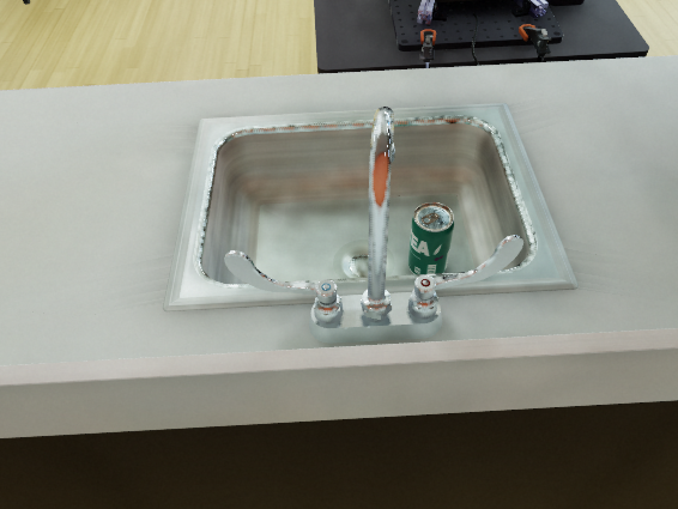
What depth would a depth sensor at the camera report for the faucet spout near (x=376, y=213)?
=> 0.475 metres
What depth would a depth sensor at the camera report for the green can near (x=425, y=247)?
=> 0.746 metres
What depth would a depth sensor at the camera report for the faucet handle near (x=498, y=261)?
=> 0.572 metres
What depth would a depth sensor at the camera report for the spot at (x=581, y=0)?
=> 1.096 metres
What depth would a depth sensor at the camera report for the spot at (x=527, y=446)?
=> 0.630 metres
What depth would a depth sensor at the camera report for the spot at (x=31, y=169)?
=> 0.819 metres
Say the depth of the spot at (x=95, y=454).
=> 0.596 metres
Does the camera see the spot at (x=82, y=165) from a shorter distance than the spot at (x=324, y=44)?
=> yes
